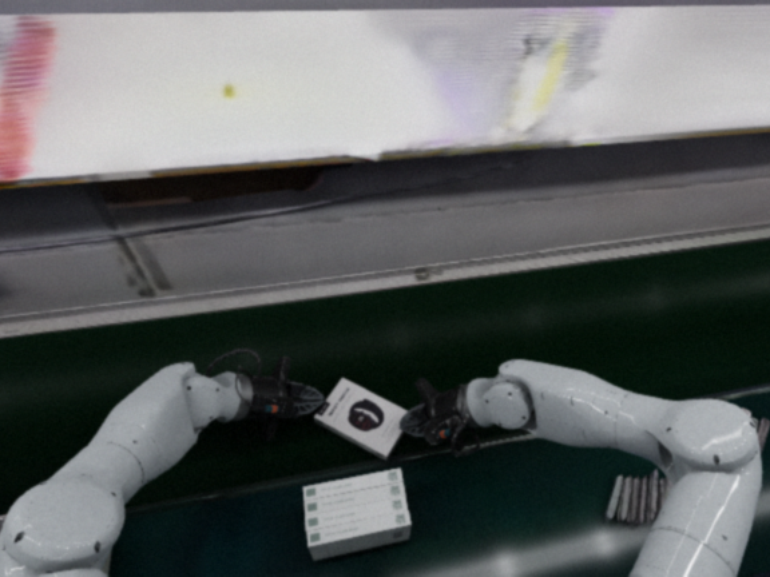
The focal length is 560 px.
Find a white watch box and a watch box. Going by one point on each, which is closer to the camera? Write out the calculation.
White watch box: at (378, 425), depth ~ 107.0 cm
Watch box: at (318, 540), depth ~ 86.5 cm
Compare the depths: 86.5 < 107.0
Closer to the camera: watch box
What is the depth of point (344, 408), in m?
1.08
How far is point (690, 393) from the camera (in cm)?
121.4
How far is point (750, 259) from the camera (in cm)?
148.2
